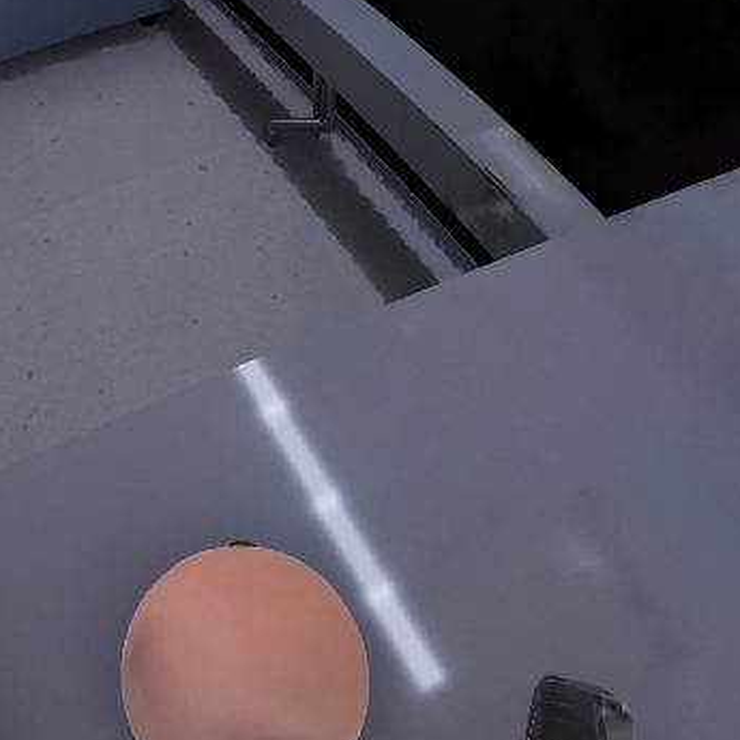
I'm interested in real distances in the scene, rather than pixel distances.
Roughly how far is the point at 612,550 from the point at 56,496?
163mm

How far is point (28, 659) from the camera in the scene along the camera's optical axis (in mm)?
181

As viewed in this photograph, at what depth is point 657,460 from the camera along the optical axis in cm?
23.3

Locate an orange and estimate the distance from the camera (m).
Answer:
(277, 700), 0.131 m

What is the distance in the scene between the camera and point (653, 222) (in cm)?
30.0

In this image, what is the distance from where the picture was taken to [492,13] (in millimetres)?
1072

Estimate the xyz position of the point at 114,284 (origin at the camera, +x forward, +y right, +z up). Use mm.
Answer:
(1396, -479, 166)

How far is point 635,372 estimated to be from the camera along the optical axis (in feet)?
0.831

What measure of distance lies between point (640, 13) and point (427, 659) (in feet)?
2.880

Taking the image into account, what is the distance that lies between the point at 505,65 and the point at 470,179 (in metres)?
0.222

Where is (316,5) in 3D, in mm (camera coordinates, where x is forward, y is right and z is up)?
(1230, -83, 629)

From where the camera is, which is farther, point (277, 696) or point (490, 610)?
point (490, 610)

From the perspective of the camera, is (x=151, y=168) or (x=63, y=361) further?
(x=151, y=168)

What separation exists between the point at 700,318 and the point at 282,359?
6.08 inches

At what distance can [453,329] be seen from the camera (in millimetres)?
257

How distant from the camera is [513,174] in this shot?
100.3cm

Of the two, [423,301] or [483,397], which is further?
[423,301]

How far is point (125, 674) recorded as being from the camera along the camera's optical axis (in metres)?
0.143
